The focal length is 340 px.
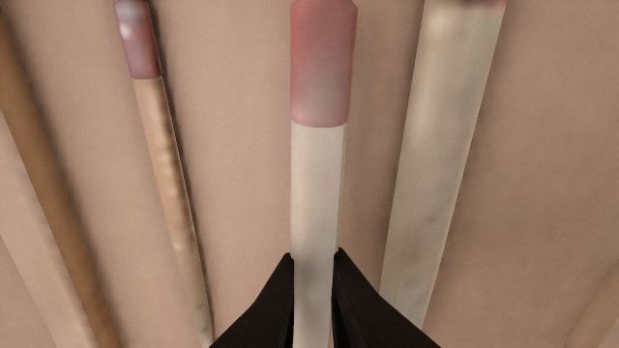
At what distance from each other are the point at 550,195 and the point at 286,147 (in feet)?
0.377

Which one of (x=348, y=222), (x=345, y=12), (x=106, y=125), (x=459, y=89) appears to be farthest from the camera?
(x=348, y=222)

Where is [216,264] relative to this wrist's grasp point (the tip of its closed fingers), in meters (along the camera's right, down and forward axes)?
(-0.045, 0.012, 0.048)

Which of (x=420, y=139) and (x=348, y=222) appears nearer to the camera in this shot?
(x=420, y=139)

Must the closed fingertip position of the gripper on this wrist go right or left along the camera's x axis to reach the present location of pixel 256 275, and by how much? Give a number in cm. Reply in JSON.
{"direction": "left", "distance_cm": 2.7}

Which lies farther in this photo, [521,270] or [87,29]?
[521,270]

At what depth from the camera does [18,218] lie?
5.08 inches

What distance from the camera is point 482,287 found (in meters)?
0.174

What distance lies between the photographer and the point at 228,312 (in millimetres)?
179

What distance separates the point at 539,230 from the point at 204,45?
0.161m

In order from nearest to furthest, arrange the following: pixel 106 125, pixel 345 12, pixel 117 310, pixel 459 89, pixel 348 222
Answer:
pixel 345 12 < pixel 459 89 < pixel 106 125 < pixel 348 222 < pixel 117 310

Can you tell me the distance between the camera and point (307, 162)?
8.7 centimetres

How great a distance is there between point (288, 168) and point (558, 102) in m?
0.104

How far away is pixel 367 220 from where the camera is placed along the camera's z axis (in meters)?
0.152

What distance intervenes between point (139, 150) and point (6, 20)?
0.182 ft

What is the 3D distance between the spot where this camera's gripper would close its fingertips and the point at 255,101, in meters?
0.061

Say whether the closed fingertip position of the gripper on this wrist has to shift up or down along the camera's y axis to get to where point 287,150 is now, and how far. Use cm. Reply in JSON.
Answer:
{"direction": "up", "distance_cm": 3.9}

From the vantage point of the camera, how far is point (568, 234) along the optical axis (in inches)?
6.24

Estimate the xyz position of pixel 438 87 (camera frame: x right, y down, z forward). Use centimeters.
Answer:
(4.0, -2.7, 10.6)

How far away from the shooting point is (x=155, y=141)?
0.122 metres

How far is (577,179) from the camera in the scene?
144 millimetres

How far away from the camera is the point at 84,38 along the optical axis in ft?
0.369

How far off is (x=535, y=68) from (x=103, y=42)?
14.8 cm

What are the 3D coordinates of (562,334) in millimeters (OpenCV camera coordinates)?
(143, 91, 195)

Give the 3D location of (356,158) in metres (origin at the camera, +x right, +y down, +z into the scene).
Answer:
(0.019, -0.006, 0.136)

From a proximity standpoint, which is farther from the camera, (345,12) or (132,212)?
(132,212)

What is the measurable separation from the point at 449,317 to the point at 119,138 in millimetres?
181
